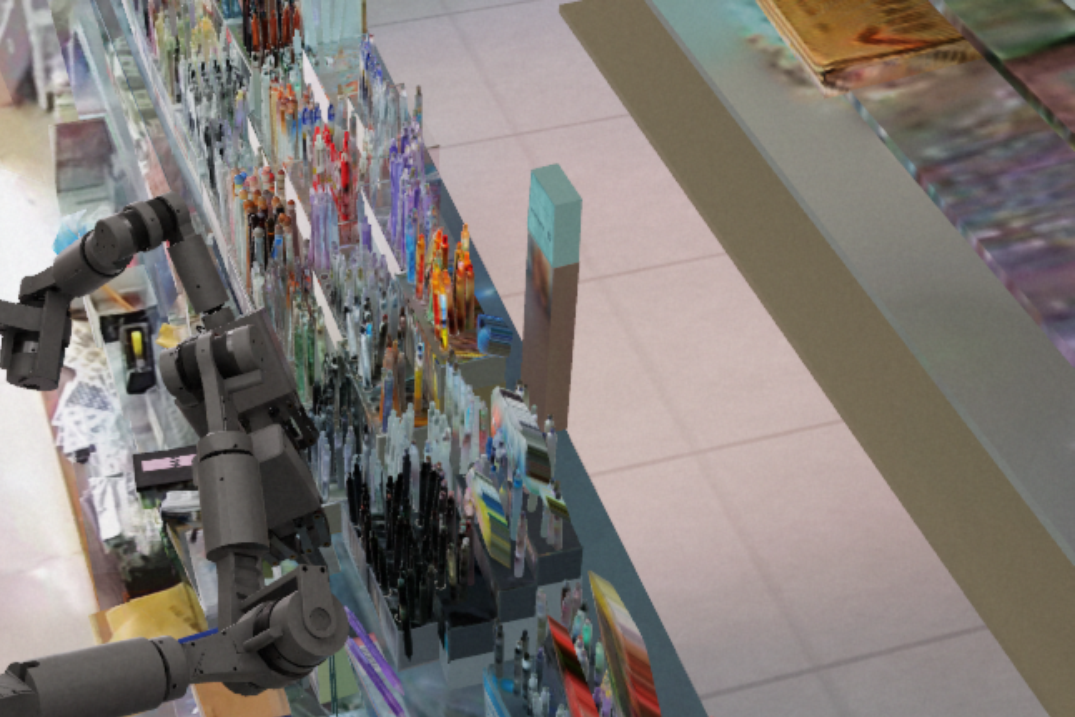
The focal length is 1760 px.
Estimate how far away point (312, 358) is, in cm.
223.8
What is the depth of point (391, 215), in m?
2.186
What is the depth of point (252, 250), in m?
2.340
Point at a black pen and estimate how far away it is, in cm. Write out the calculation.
Location: (390, 528)
Edge pixels: (352, 455), (438, 660)
Apparent size = sqrt((438 - 352)**2 + (660 - 455)**2) = 222 px
Physical size ~ 25.6 cm
Distance from the camera = focal length * physical size / apparent size = 1760 * 25.6 / 222 = 203.0 cm
